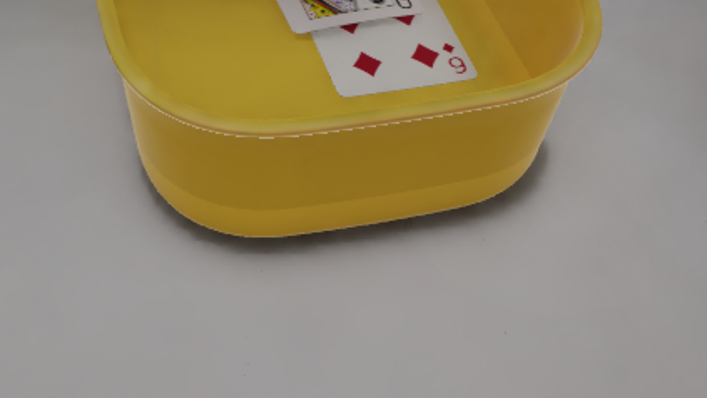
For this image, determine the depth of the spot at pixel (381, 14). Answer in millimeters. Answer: ~482 millimetres
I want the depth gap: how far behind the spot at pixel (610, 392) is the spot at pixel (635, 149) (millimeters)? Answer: ~73 millimetres
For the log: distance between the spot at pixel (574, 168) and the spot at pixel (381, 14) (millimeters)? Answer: ~98 millimetres
